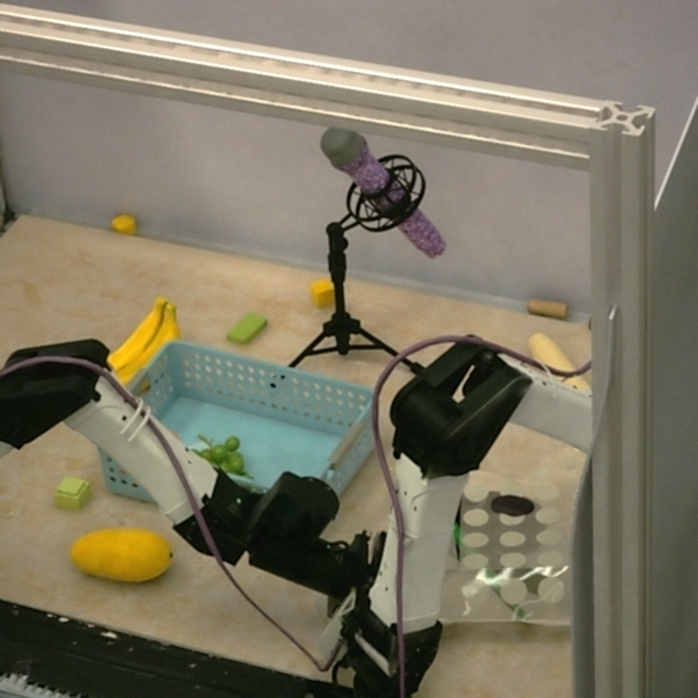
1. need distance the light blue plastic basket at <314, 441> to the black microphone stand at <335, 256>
~0.23 m
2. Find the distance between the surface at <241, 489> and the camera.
~2.89 m
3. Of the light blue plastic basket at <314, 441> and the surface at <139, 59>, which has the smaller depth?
The surface at <139, 59>
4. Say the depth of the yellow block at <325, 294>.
~3.45 m
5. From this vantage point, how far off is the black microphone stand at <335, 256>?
~3.26 m
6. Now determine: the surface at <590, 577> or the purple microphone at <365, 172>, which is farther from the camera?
The purple microphone at <365, 172>
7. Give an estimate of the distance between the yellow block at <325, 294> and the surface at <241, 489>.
~0.61 m
